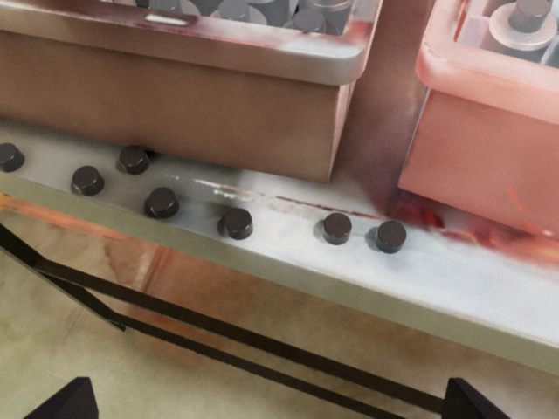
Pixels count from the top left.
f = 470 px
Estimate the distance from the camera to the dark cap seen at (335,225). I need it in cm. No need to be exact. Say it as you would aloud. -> twenty-seven centimetres
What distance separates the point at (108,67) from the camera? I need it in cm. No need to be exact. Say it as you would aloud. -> twenty-five centimetres
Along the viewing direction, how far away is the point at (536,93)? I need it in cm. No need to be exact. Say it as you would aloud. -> eighteen centimetres
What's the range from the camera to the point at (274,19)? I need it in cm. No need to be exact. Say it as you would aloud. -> twenty-eight centimetres
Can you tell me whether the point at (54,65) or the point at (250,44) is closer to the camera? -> the point at (250,44)
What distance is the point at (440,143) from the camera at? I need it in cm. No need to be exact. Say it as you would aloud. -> twenty-five centimetres
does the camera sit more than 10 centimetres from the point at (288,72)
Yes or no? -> yes
